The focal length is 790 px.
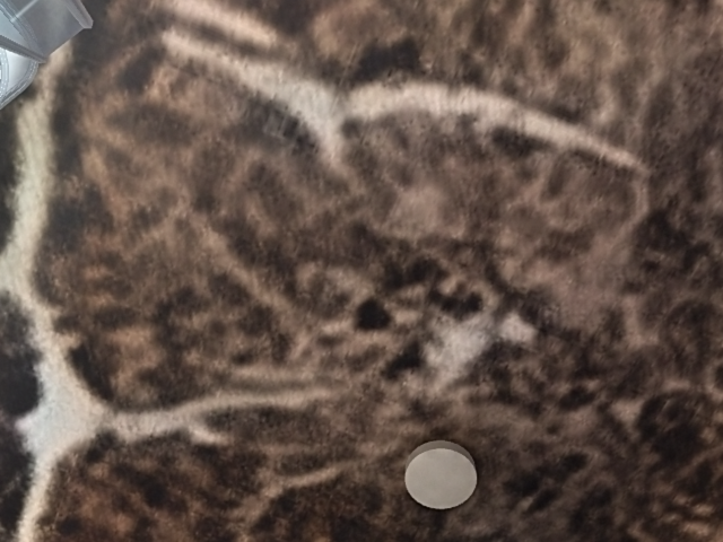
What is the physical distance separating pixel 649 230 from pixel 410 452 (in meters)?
0.054

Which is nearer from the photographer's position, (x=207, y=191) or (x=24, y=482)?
(x=207, y=191)

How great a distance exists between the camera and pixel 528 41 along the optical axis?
0.361 ft

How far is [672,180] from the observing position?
0.117m

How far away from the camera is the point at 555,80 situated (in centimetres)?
11.2

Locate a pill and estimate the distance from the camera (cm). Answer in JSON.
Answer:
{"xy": [430, 475], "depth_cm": 13.2}

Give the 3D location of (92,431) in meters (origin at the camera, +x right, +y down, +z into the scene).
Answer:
(-0.046, 0.027, 0.135)

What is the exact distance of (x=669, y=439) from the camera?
0.135 meters

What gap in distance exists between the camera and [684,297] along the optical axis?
125 mm

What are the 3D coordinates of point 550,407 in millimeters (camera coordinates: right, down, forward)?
(32, 23, 133)

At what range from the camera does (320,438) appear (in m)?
0.135

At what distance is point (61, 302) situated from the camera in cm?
12.5

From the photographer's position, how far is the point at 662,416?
133 millimetres

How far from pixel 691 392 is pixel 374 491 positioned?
5.6cm

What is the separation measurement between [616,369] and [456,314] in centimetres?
2.8

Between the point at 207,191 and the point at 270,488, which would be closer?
the point at 207,191

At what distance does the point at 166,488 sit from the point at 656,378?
0.086 metres

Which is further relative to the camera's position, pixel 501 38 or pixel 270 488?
pixel 270 488
